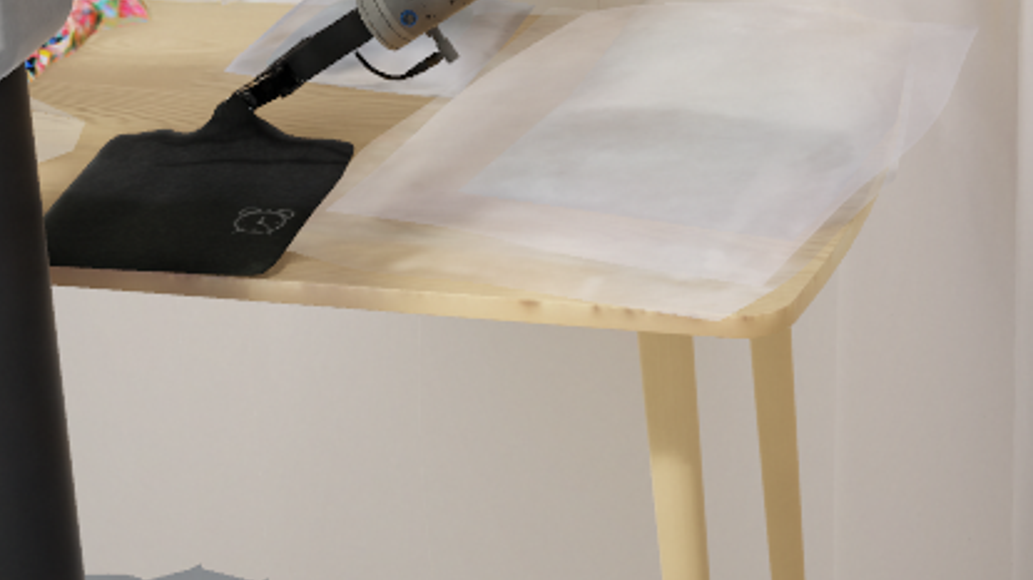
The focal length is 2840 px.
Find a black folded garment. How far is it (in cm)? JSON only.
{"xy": [205, 195], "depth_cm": 219.0}
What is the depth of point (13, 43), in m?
1.843
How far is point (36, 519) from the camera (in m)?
1.999
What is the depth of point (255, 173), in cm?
222.6
